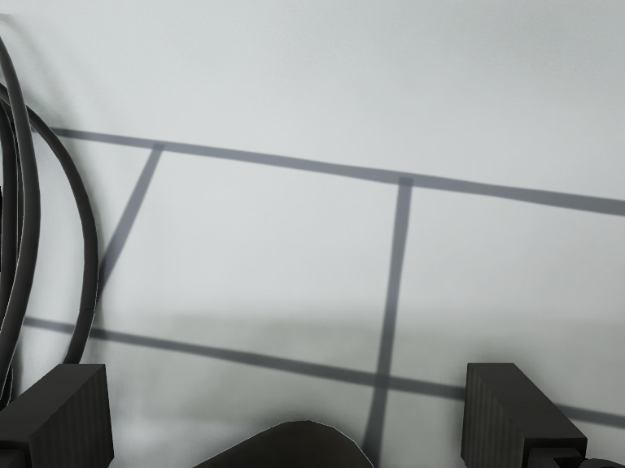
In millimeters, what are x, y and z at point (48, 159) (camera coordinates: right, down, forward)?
(-72, -20, 114)

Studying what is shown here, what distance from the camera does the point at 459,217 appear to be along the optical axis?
10.6 centimetres

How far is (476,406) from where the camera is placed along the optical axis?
2.64 inches

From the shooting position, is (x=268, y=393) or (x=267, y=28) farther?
(x=267, y=28)

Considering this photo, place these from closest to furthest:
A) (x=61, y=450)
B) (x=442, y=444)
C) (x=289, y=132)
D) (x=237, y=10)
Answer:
(x=61, y=450) < (x=442, y=444) < (x=289, y=132) < (x=237, y=10)

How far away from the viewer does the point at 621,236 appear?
104 millimetres

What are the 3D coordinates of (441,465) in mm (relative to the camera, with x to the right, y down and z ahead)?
(26, 47, 83)

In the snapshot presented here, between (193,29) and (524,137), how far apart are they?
0.11m

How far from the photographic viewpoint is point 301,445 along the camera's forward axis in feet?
0.21

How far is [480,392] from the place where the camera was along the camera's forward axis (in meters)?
0.07

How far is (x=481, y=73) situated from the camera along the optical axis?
126 millimetres

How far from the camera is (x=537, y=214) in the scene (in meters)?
0.11

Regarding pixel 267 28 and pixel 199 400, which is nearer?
pixel 199 400

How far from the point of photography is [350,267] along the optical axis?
0.10 m

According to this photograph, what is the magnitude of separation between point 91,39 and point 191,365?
11.0 cm

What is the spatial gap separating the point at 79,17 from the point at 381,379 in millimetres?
146

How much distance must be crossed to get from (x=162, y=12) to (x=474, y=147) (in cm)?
11.0

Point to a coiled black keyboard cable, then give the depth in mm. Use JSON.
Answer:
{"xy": [19, 287], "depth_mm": 81}
